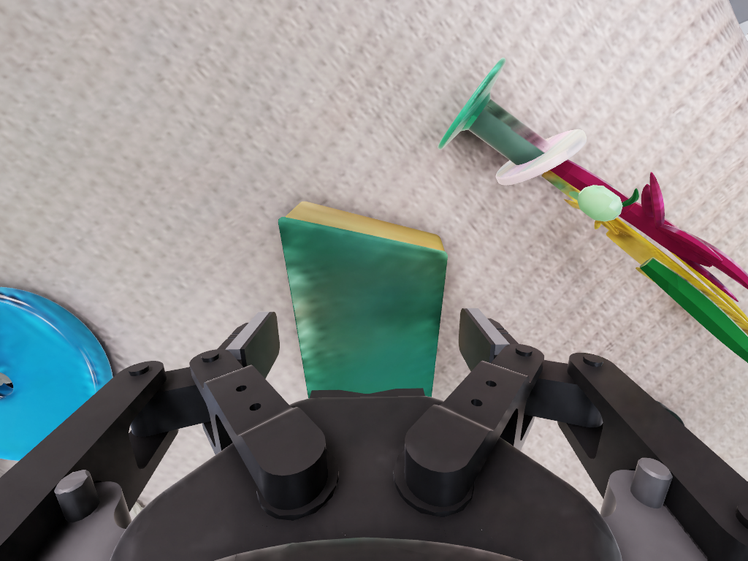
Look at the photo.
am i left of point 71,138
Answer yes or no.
no
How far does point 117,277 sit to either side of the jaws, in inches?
left by 5.4 in
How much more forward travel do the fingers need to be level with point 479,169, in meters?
0.027 m
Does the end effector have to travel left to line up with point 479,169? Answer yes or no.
no
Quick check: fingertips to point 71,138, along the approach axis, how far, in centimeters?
2.6 cm
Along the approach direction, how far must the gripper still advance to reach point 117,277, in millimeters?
26 mm
